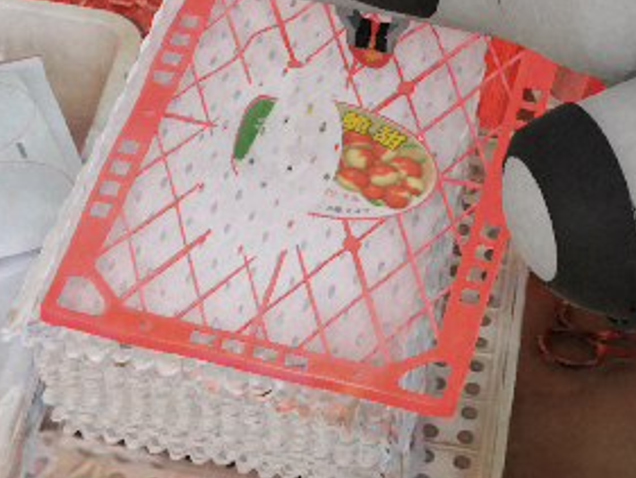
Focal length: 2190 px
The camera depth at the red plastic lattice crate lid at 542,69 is 5.5 ft.
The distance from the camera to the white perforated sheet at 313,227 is 5.1 ft.
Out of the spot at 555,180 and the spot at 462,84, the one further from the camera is the spot at 462,84.
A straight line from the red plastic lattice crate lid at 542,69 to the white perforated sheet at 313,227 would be 0.8 ft long.
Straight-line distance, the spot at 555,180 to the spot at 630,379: 3.3 ft.
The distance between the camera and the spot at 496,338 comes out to 5.8 ft.
